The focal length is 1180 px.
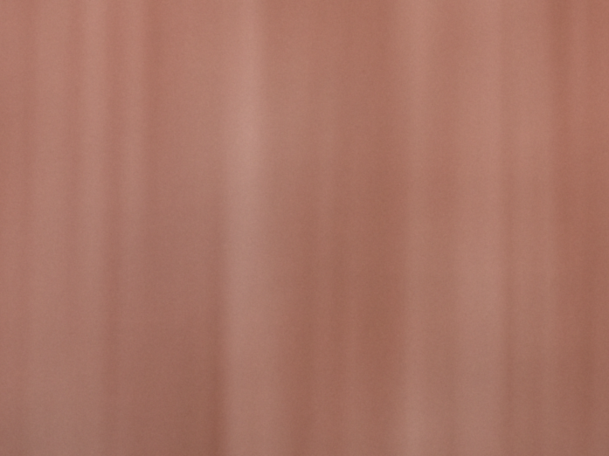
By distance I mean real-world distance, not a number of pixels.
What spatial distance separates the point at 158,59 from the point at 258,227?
0.054 ft

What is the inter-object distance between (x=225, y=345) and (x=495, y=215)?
25 millimetres

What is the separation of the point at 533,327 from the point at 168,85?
37 mm

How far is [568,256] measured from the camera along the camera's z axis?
98mm

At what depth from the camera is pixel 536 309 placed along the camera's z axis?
0.098 meters

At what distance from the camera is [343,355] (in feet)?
0.323

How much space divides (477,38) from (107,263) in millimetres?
36

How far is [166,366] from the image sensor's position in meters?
0.098

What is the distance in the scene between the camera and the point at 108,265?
98 mm

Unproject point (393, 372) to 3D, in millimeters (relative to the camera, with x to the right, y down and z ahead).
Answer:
(7, 12, 98)

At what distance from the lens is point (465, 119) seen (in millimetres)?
98

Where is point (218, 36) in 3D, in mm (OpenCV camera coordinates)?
(-7, -16, 98)

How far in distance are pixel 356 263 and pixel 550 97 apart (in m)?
0.021

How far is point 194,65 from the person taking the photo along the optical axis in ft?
0.323

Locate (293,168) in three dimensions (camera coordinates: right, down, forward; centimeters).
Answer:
(-0.1, -0.5, 9.8)

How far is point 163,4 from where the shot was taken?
0.098 m

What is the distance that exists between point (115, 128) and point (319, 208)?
1.8cm

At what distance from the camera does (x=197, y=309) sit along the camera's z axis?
0.323 ft
